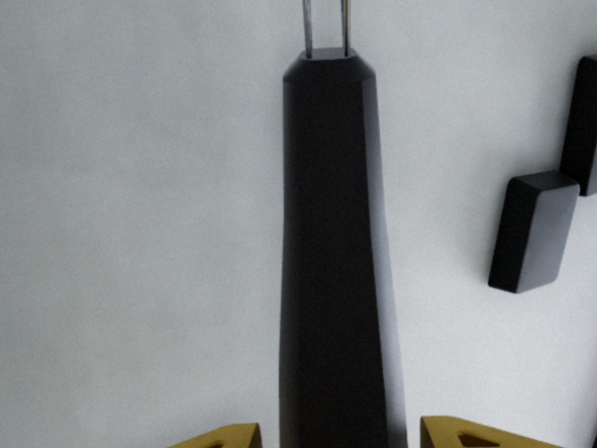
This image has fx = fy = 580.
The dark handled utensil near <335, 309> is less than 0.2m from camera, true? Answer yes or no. yes
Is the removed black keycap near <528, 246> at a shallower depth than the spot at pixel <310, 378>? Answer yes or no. no
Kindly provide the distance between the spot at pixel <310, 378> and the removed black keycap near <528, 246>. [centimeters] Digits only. 8.0
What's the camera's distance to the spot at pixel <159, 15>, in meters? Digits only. 0.077
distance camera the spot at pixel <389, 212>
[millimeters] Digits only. 113
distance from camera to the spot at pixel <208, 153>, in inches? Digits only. 3.4
